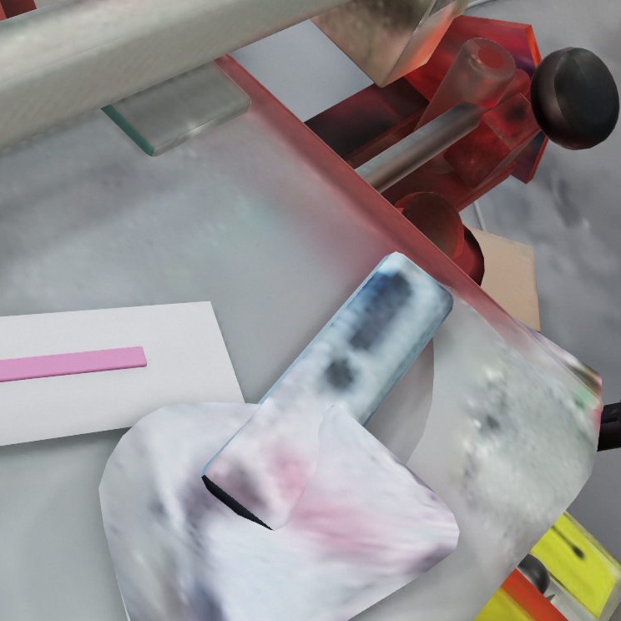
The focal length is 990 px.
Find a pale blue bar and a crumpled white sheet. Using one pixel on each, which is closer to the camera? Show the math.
Pale blue bar: at (392, 302), depth ≈ 25.2 cm
Crumpled white sheet: at (356, 503), depth ≈ 21.4 cm
Depths: 21.4 < 25.2
Closer: crumpled white sheet
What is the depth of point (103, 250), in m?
0.237
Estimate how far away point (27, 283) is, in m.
0.223
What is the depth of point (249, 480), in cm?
21.0
